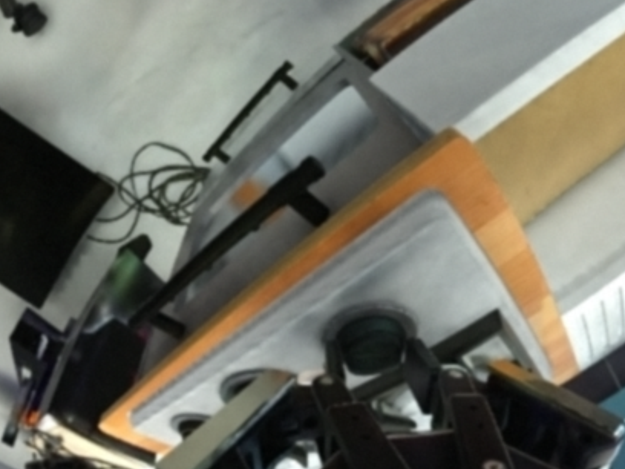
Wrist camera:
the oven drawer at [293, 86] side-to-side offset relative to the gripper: left 5.1cm
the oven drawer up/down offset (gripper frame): up 23.8cm
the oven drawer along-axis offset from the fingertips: 35.3cm
